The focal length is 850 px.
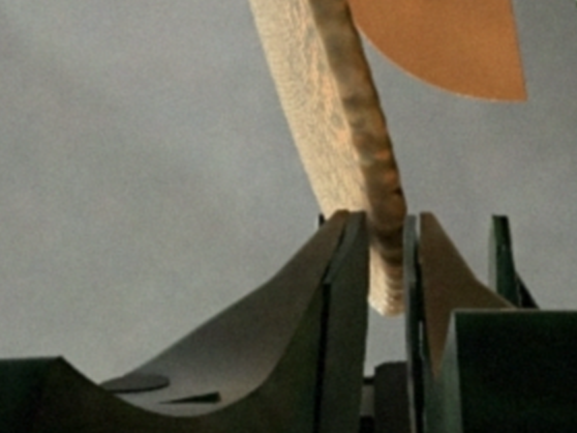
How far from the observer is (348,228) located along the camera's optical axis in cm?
13.6

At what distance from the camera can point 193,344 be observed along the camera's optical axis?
0.303ft

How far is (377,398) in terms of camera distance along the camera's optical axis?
294 mm

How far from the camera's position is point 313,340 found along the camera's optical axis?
0.11m

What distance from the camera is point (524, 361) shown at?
0.03 m

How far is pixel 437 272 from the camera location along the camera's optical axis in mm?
111

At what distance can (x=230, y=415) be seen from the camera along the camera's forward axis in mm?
66

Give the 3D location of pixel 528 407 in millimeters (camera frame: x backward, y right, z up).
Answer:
(-33, 9, -7)

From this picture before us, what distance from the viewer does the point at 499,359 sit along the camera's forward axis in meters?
0.04

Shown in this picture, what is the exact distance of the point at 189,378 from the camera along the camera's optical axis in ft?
0.27
